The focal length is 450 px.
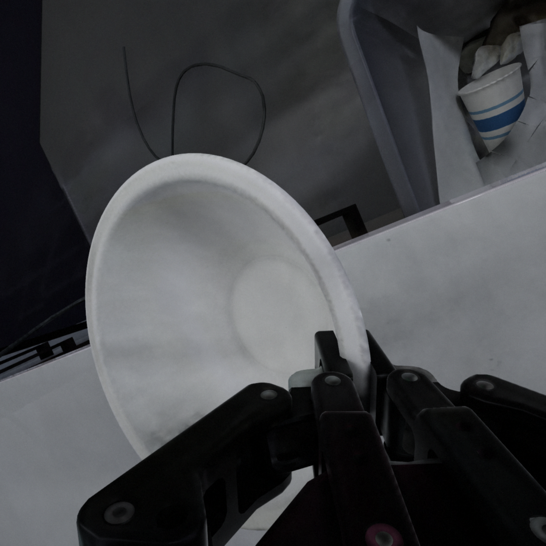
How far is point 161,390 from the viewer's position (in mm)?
234

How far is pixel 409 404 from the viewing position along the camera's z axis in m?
0.111

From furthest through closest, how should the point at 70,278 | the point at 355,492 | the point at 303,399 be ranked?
1. the point at 70,278
2. the point at 303,399
3. the point at 355,492

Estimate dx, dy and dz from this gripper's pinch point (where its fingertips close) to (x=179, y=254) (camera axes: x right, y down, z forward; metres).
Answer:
(-0.074, -0.041, 0.060)

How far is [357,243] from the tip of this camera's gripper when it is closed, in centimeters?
10.5

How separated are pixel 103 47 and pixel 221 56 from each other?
471 mm

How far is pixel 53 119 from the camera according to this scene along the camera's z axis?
1.661 meters

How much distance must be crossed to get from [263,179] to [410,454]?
0.096 meters

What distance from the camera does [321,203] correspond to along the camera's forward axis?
1.203 meters

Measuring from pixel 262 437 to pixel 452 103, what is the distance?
2.185 feet

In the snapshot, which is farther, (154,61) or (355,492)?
(154,61)

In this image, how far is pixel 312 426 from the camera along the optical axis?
117 mm

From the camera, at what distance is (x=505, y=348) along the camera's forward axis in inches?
9.21

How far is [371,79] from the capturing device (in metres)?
0.530

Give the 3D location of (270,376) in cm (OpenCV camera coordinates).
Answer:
(-0.1, 5.6, 24.2)

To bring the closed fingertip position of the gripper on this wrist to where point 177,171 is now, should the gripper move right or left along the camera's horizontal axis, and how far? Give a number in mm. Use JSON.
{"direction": "left", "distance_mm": 62}

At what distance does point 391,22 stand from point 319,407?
2.024ft

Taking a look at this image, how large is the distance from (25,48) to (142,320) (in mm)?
1837

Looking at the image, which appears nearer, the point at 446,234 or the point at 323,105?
the point at 446,234

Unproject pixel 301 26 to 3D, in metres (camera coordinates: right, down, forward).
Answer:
(0.070, -0.609, 1.100)

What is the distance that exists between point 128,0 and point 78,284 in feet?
3.564

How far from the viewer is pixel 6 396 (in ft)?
1.809

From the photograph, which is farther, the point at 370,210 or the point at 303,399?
the point at 370,210

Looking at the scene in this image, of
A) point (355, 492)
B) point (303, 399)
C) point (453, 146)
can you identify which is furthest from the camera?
point (453, 146)

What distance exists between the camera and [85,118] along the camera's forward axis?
1574 millimetres

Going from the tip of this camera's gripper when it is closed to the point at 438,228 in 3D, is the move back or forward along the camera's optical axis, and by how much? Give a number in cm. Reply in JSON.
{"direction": "forward", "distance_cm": 6.4}

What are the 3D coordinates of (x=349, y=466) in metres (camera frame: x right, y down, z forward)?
(0.014, 0.036, 0.083)
